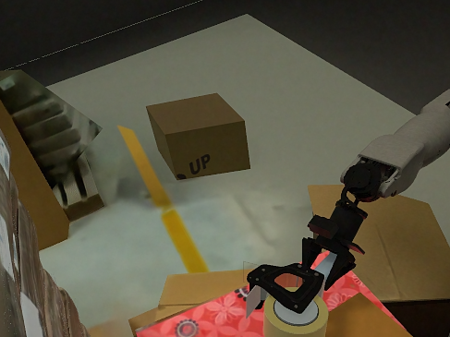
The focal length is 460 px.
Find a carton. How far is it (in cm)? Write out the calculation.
Position in the image: (193, 142)
Opposite edges: (192, 97), (205, 176)
Apparent size = √((205 - 192)² + (176 - 97)²) = 80 px
True size ≈ 51.4 cm
Depth = focal length × true size / apparent size = 460 × 51.4 / 80 = 295.6 cm
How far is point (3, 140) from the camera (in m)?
0.74
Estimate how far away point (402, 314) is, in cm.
138.3
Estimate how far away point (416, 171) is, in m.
0.94
